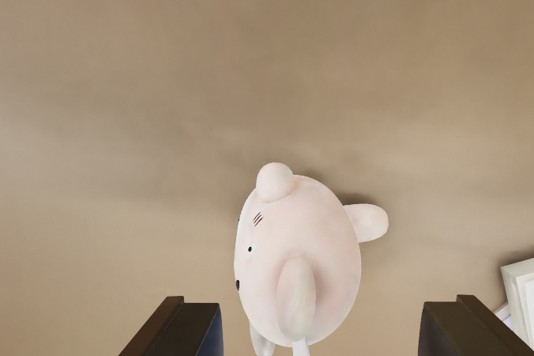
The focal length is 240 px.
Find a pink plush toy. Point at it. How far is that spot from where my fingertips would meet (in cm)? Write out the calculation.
Where the fingertips would meet: pixel (318, 313), depth ≈ 7.3 cm
Pink plush toy: pixel (309, 235), depth ≈ 10.5 cm
Ahead = object depth - fingertip depth = 10.5 - 7.3 = 3.2 cm
Right of the fingertips ≈ -0.1 cm
Down from the fingertips ≈ -1.6 cm
Distance = sqrt(ahead^2 + right^2 + down^2) = sqrt(3.2^2 + (-0.1)^2 + (-1.6)^2) = 3.6 cm
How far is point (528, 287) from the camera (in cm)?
16.9
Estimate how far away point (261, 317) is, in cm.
10.4
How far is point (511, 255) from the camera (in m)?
0.191
